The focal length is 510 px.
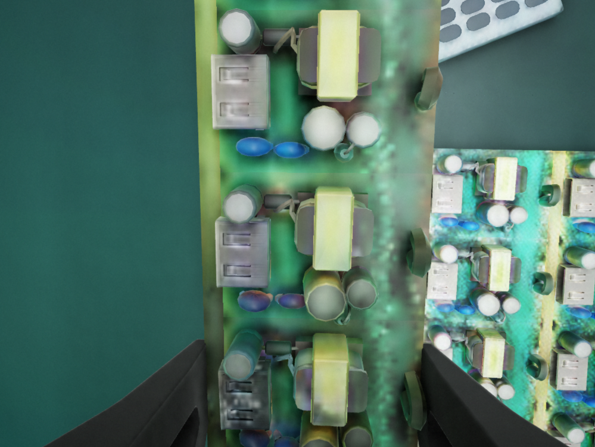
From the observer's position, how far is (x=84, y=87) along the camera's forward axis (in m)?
0.187

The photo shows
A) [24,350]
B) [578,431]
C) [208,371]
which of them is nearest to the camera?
[208,371]

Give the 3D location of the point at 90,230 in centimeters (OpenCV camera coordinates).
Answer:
(-7.9, 0.3, 19.2)

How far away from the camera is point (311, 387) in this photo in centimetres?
9.7

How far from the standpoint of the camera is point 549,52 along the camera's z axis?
17.5 cm

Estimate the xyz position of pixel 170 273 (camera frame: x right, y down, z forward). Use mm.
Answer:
(-48, 19, 192)

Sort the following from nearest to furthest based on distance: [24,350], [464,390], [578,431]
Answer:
1. [464,390]
2. [578,431]
3. [24,350]

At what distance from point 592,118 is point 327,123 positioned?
0.134 meters

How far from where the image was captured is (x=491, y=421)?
0.074m

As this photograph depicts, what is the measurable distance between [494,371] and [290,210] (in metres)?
0.117

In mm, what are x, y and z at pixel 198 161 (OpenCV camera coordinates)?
(-37, -23, 187)

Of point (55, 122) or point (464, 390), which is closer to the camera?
point (464, 390)

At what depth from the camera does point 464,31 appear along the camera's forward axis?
0.169 metres

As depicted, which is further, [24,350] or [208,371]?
[24,350]

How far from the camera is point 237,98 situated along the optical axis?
0.092 metres

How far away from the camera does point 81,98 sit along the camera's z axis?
0.187 meters

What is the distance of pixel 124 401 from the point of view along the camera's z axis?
80 millimetres

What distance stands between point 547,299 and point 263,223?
0.131 metres

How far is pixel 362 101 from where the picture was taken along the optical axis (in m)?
0.098

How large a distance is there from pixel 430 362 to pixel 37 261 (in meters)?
0.159

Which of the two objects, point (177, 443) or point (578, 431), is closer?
point (177, 443)
